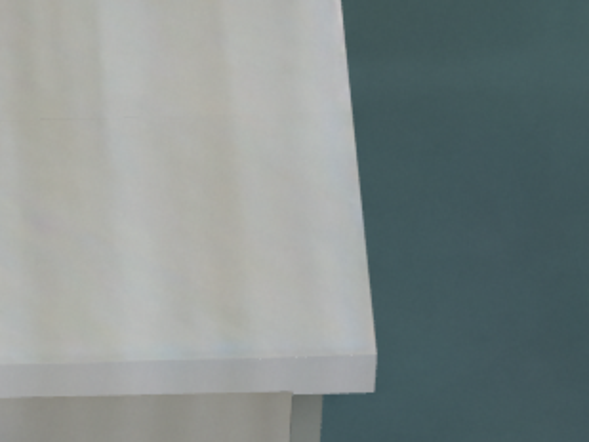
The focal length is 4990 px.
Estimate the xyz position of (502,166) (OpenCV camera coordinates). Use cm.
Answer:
(16.0, -4.2, 384.0)

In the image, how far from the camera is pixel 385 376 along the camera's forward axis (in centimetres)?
368.6

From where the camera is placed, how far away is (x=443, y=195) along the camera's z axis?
3816mm

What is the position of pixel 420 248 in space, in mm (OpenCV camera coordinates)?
(95, 21, 3777)

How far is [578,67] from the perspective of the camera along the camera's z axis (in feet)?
12.856

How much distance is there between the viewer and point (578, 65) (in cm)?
392.0

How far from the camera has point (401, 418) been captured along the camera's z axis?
12.001 ft

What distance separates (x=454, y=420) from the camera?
12.004ft

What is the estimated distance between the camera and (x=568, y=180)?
12.576 ft

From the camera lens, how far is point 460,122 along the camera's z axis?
387.1 cm

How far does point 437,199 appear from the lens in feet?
12.510
